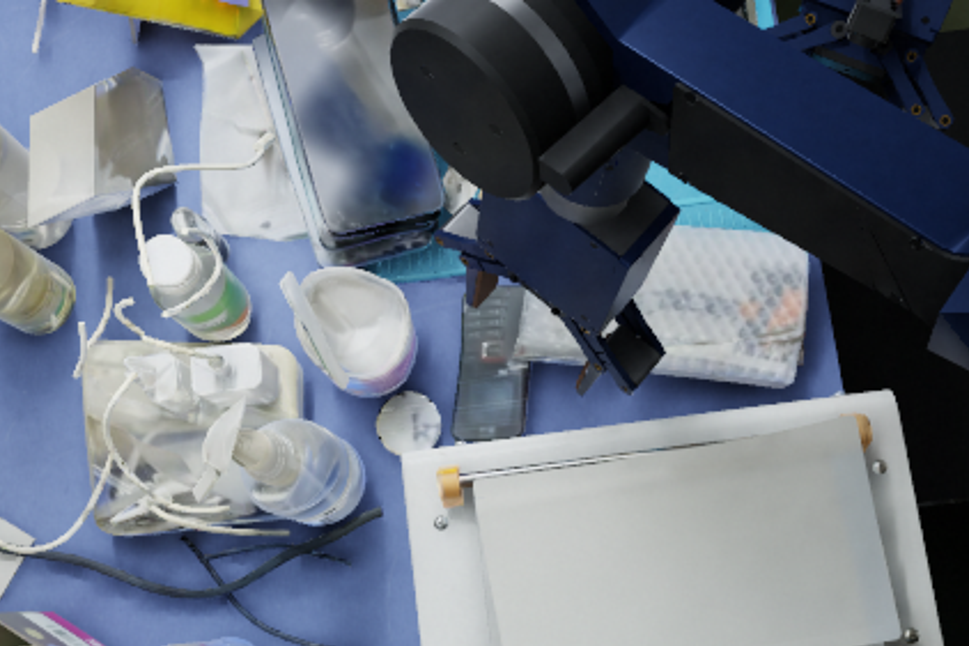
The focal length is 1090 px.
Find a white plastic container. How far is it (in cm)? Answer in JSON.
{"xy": [354, 313], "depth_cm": 67.2}
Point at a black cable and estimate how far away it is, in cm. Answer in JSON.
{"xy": [269, 564], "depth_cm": 67.8}
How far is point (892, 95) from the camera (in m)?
0.685
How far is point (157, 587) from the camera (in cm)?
68.6
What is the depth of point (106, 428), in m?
0.618
